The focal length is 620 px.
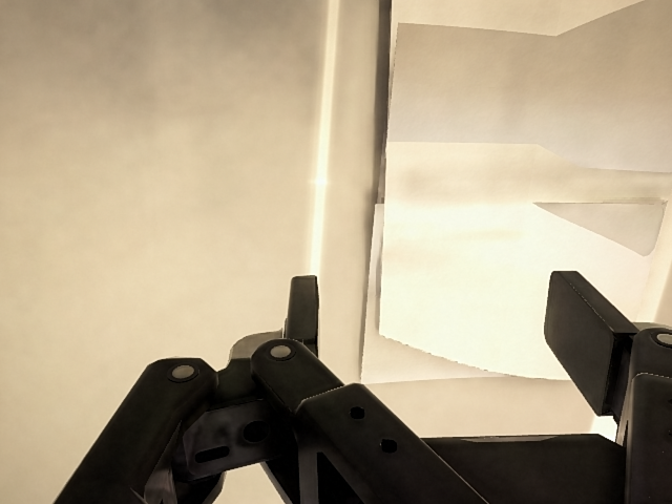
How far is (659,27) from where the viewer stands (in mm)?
220

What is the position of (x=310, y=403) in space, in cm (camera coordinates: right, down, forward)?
(-0.4, 2.4, 9.9)

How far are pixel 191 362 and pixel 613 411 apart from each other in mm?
92

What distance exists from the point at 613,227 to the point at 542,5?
0.09 m

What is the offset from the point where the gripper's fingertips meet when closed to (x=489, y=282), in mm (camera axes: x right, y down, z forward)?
(38, 1, 83)

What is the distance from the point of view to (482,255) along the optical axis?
0.826 feet

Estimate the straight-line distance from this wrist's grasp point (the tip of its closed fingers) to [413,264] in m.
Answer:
0.08

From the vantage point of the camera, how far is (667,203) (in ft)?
0.82

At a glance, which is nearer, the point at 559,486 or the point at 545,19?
the point at 559,486

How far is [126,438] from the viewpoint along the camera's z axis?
0.10 metres

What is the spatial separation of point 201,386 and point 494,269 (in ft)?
0.56

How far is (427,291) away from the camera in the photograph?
258 millimetres

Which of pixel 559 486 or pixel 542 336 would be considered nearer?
pixel 559 486

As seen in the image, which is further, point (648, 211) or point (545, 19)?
point (648, 211)

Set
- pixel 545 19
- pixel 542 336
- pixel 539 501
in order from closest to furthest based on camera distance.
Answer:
pixel 539 501
pixel 545 19
pixel 542 336

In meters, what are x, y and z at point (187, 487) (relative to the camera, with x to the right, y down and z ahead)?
(-0.029, 0.045, 0.119)

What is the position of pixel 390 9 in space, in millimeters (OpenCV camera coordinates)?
(19, -86, 220)

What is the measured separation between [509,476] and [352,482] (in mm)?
24

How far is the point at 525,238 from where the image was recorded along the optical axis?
249 mm

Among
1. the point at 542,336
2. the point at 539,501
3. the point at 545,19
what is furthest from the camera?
the point at 542,336

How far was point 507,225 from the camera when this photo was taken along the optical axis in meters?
0.25

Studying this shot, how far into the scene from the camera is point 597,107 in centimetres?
22.8

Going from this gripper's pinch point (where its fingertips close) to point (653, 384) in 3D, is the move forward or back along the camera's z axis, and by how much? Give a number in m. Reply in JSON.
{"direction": "back", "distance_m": 0.072}

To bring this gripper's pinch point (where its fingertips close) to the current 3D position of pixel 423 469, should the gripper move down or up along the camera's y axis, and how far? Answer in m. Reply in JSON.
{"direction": "down", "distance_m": 0.018}

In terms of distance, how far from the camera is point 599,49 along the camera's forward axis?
0.726ft

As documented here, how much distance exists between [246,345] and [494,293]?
0.15m

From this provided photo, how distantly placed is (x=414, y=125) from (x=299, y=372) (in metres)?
0.14
